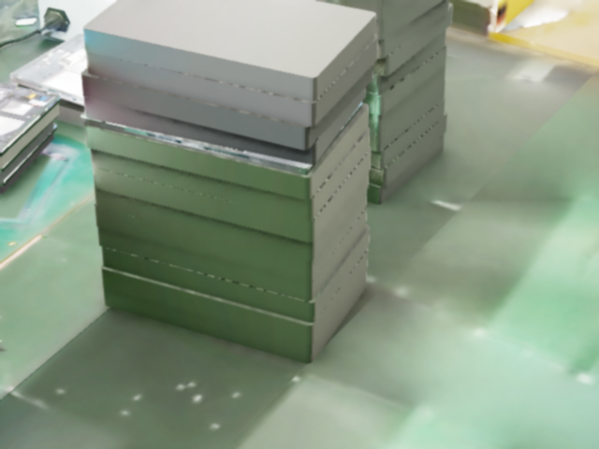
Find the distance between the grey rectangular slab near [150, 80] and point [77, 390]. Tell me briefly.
Just about 1.1 feet.
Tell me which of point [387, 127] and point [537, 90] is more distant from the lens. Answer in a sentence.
Point [537, 90] is the farther one.
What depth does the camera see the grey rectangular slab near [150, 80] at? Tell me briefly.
About 4.9 feet.
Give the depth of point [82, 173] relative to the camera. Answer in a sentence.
I'd estimate 6.2 feet.
